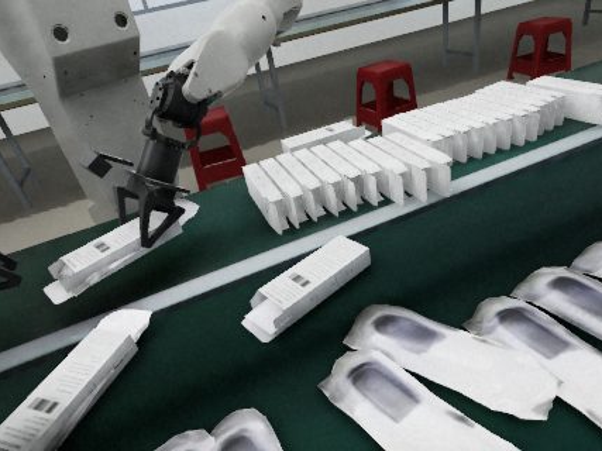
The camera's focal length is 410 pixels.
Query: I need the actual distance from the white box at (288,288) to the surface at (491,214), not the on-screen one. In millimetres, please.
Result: about 356 mm
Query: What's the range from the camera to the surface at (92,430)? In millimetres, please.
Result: about 458 mm
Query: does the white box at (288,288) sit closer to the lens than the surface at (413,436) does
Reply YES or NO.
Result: NO
